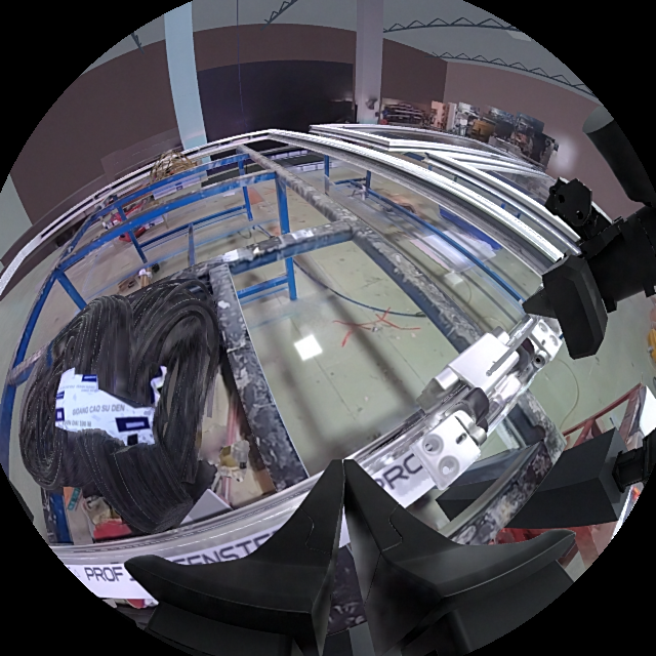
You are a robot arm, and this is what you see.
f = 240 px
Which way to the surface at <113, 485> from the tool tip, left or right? For the surface at <113, 485>, it's left.
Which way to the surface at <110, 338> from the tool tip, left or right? For the surface at <110, 338>, it's left.
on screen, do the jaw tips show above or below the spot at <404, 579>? The jaw tips appear above the spot at <404, 579> in the image.
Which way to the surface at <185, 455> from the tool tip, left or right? For the surface at <185, 455>, it's left.
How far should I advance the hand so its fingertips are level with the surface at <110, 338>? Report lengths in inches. Around 5.0 inches to go.
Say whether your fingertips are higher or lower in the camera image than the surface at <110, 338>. The fingertips are lower in the camera image.
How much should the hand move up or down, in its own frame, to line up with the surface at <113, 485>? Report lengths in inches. It's 4.1 inches down in the gripper's frame.
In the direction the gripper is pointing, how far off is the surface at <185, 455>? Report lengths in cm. 16.9 centimeters in the pointing direction.
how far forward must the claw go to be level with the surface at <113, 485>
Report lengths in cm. About 4.2 centimeters.
